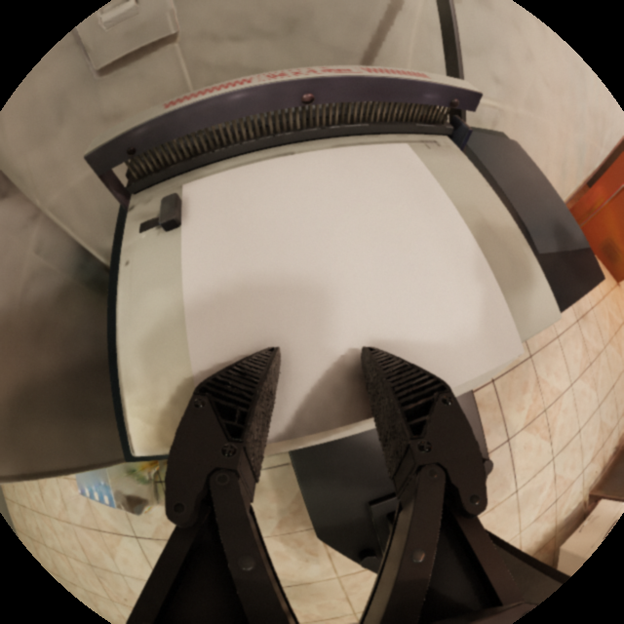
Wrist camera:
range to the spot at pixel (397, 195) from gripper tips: 13.3cm
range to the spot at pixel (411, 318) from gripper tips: 5.8cm
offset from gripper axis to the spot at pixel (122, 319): left: 14.0cm, up: 1.0cm
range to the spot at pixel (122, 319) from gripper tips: 14.2cm
